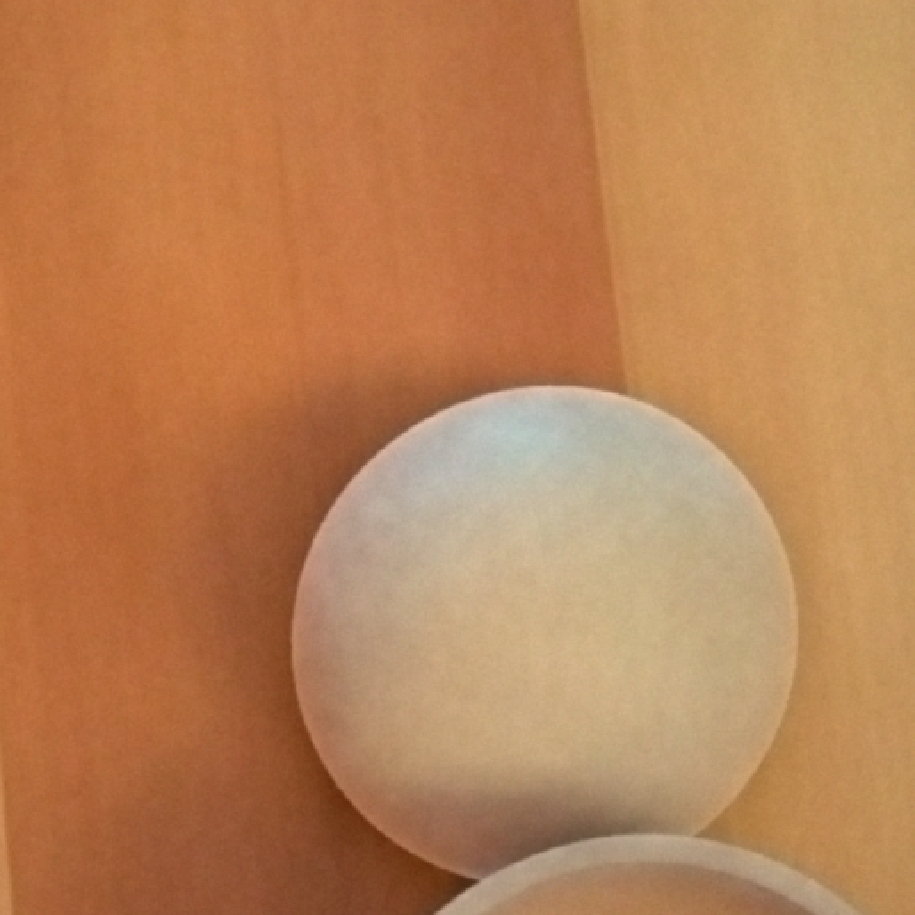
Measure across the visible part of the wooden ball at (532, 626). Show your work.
Real span ≈ 4.1 cm
Opposite edges: (293, 677), (790, 573)
Apparent span = √((790 − 293)² + (677 − 573)²) = 508 px
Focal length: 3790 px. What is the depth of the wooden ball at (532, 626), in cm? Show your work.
Distance from the camera = focal length × real span / apparent span = 3790 × 4.1 / 508 = 30.6 cm
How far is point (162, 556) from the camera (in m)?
0.344
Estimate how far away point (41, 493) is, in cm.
34.6
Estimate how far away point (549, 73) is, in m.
0.351
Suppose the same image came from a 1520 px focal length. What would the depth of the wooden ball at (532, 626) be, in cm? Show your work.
Distance from the camera = focal length × real span / apparent span = 1520 × 4.1 / 508 = 12.3 cm
